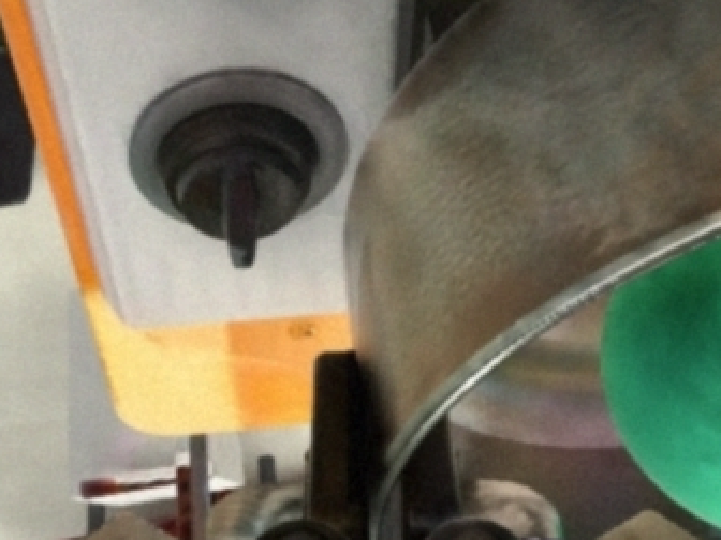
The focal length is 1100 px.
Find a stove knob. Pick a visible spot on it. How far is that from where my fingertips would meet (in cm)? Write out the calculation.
Where the fingertips would meet: pixel (378, 396), depth ≈ 16.2 cm
Stove knob: pixel (254, 185), depth ≈ 23.4 cm
Forward = object depth − fingertip depth = 23.4 − 16.2 = 7.2 cm
Right of the fingertips ≈ -2.5 cm
Down from the fingertips ≈ -3.8 cm
Distance = √(forward² + right² + down²) = √(7.2² + (-2.5)² + (-3.8)²) = 8.5 cm
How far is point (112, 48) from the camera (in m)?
0.225
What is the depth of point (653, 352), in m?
0.162
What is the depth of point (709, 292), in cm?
15.6
